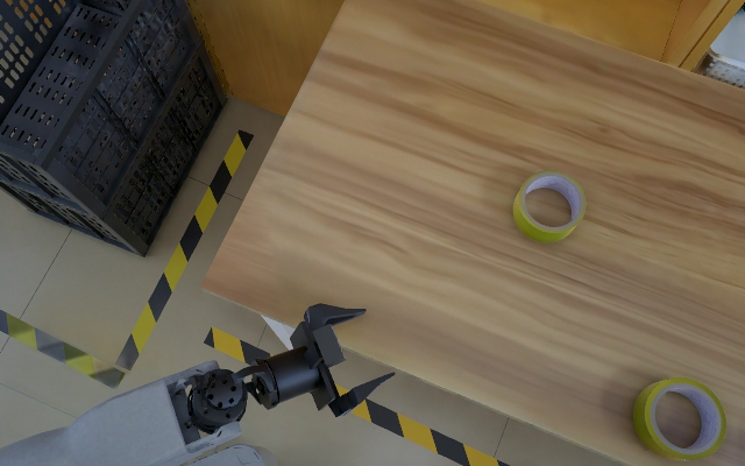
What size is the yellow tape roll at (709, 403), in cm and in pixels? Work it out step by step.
Actual size ≈ 10.2 cm
Edge pixels: (679, 377), (679, 460)
Size in the image = 460 - 377 = 83 px
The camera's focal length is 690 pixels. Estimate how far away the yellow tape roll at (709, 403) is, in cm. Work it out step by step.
Distance = focal length * actual size / size in the image = 690 * 10.2 / 83 = 84.8 cm
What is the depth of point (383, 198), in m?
1.020
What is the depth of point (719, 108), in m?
1.061
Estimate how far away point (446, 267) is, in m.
0.986
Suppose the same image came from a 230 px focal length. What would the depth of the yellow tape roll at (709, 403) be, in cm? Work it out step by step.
Distance = focal length * actual size / size in the image = 230 * 10.2 / 83 = 28.3 cm
